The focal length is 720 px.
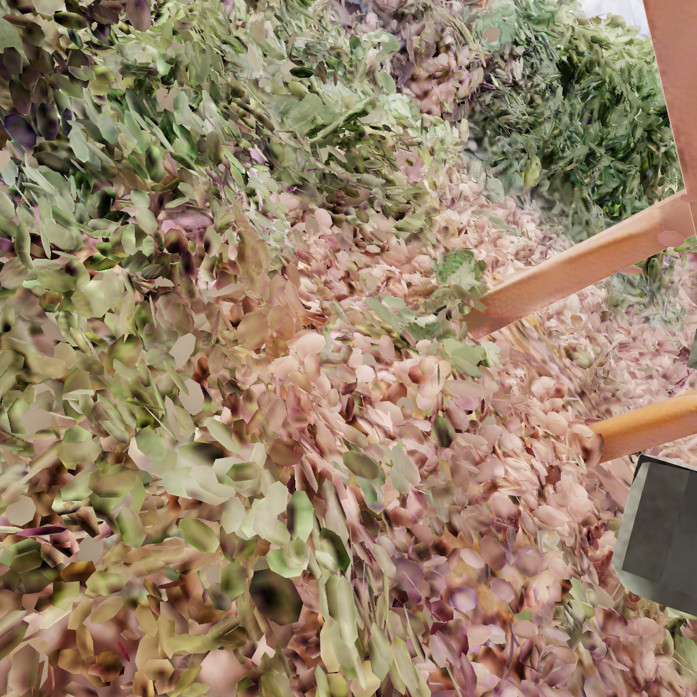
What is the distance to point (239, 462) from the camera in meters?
0.25

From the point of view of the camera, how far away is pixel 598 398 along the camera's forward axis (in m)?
0.63

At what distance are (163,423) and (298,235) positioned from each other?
12.8cm

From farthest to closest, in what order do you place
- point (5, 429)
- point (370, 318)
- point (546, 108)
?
1. point (546, 108)
2. point (370, 318)
3. point (5, 429)

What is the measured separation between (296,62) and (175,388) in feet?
0.69

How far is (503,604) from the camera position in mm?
387

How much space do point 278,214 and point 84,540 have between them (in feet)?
0.57

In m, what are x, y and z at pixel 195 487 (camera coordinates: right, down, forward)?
(-0.053, 0.048, 0.249)

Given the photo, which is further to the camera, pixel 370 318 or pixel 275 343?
pixel 370 318

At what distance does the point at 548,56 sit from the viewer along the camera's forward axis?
0.88 meters

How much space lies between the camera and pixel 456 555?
0.38 metres

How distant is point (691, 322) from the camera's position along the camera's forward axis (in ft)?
3.43

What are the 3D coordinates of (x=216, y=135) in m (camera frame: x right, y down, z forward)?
(-0.059, -0.095, 0.322)

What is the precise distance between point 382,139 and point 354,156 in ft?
0.07

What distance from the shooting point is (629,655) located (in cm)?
48.8

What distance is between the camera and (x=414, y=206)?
0.52 metres

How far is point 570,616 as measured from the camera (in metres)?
0.40

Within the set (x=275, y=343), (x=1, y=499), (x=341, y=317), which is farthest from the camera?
(x=341, y=317)

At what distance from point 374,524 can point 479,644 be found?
0.09 metres

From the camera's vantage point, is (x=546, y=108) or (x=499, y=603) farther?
(x=546, y=108)

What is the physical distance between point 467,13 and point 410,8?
68 mm

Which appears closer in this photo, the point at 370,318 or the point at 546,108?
the point at 370,318

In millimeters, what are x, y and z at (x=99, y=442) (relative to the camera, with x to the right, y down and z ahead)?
(-108, 41, 314)
